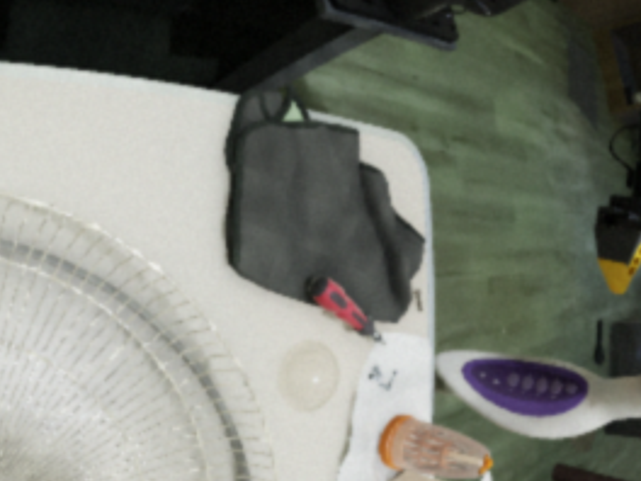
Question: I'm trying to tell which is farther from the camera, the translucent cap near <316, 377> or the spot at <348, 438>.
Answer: the spot at <348, 438>

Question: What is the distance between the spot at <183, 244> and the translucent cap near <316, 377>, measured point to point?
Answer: 5.6 in

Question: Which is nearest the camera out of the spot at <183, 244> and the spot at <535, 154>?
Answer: the spot at <183, 244>

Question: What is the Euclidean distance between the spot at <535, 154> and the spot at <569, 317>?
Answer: 26.1 in

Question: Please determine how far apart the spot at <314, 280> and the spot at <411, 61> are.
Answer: 47.1 in

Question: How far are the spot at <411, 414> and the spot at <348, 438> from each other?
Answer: 3.4 in

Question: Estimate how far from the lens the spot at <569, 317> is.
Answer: 78.0 in

